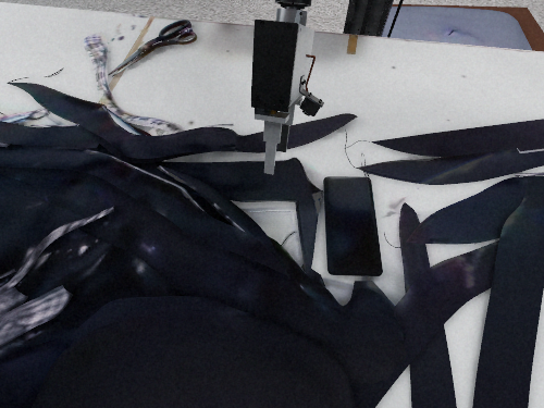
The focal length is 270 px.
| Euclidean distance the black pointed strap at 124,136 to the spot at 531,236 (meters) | 0.694 |
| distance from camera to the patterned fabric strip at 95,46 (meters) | 0.650 |
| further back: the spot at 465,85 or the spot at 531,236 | spot at 465,85 |
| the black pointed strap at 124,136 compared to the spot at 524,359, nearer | spot at 524,359 |
